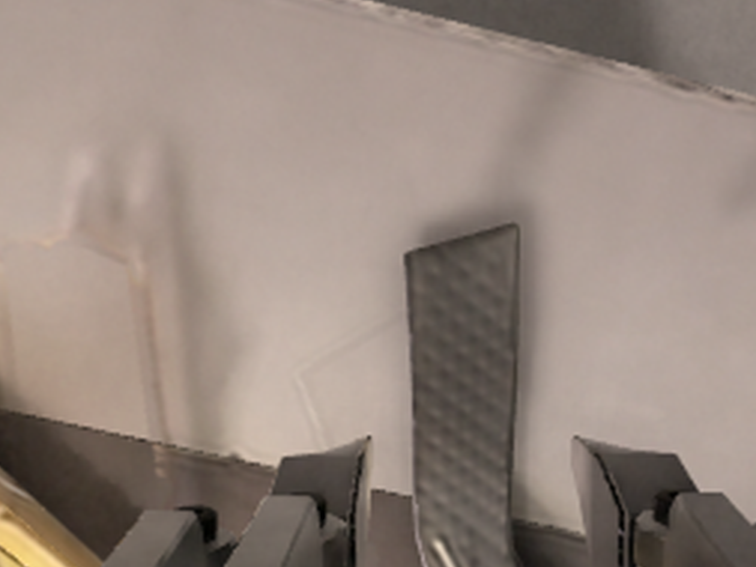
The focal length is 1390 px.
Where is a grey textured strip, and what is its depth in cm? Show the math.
Pixel: (452, 276)
Endpoints: (412, 418), (516, 413)
Apparent size = √((516 - 412)² + (418 - 413)²) = 104 px
Actual size ≈ 1.9 cm
Distance = focal length · actual size / apparent size = 1390 · 1.9 / 104 = 25.4 cm
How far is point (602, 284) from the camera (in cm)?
25.3
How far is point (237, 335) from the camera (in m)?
0.252
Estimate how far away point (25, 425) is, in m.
0.253
